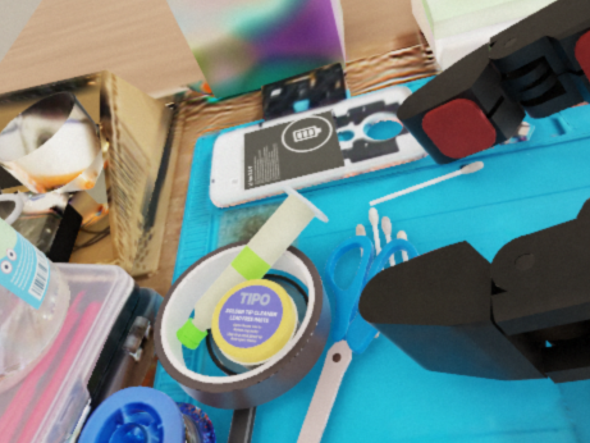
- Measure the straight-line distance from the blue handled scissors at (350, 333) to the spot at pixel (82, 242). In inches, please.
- about 8.7 inches
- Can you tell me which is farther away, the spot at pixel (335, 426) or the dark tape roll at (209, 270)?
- the dark tape roll at (209, 270)
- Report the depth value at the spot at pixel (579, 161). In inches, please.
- about 10.5 inches
